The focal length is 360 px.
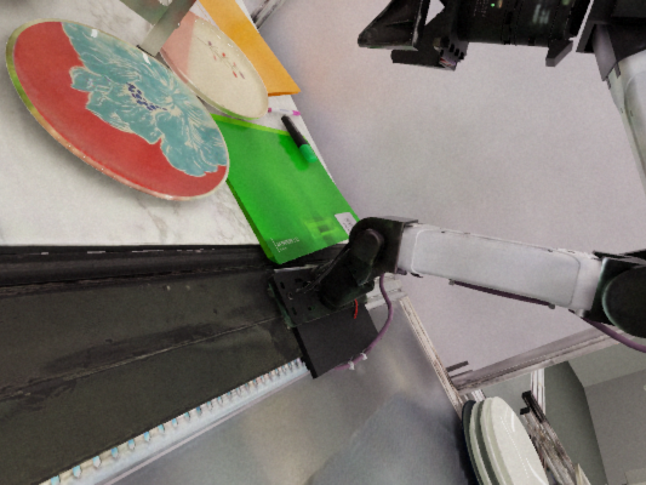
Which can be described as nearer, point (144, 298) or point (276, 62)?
point (144, 298)

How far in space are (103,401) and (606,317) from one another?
422 mm

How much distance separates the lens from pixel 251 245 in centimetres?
46.6

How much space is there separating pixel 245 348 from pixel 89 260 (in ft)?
0.52

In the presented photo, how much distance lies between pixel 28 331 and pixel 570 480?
117.6cm

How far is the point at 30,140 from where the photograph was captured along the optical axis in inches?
12.28

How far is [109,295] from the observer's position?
293mm

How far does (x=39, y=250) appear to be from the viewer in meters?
0.28

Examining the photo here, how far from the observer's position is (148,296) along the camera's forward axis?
12.49 inches

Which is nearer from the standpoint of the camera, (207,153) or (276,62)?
(207,153)

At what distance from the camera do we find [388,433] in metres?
0.47

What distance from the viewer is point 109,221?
328 mm

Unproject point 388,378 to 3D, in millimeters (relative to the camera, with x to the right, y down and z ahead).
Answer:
(98, 203, 535)

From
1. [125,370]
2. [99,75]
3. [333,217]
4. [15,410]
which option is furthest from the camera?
[333,217]

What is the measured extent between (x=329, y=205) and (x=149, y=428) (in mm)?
474

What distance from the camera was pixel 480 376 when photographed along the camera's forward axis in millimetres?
692

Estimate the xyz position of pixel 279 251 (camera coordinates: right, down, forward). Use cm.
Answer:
(-5.7, 1.2, 47.7)
